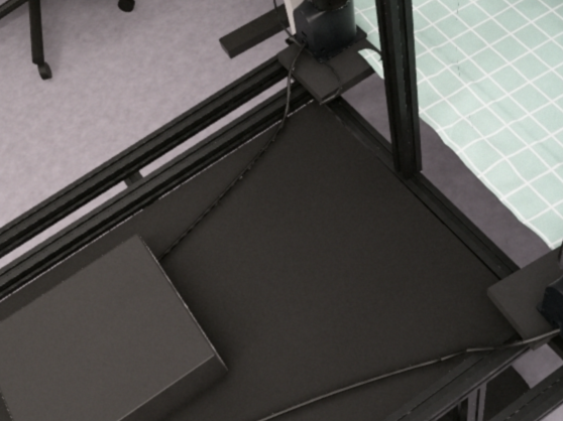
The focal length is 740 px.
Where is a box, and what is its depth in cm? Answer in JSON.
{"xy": [79, 375], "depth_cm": 95.4}
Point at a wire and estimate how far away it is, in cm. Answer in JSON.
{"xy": [384, 375], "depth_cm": 93.4}
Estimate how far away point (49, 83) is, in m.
2.437
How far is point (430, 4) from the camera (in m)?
1.221
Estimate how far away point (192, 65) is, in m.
2.339
